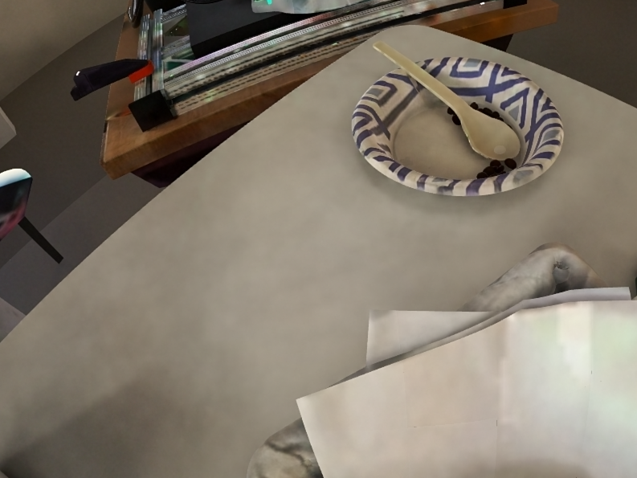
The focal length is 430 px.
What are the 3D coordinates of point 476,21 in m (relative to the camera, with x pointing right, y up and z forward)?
(0.189, 0.262, 0.443)

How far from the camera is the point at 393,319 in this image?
13.1 centimetres

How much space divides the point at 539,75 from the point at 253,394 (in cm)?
35.7

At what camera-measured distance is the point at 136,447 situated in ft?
0.737

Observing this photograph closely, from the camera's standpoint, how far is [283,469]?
0.411ft

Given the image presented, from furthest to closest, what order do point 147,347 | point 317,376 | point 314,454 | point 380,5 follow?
point 380,5
point 147,347
point 317,376
point 314,454

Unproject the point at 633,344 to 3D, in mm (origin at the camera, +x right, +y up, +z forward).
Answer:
(99, -35, 107)

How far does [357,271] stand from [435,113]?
155mm

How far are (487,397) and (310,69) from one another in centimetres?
39.6

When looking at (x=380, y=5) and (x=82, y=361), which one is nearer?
(x=82, y=361)

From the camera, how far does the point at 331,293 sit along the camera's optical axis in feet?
0.854

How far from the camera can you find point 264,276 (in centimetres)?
27.7

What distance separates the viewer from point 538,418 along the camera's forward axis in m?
0.130

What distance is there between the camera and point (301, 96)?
1.254ft

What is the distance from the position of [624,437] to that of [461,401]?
0.208ft

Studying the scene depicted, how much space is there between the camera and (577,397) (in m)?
0.123

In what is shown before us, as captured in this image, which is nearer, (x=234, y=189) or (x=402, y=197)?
(x=402, y=197)
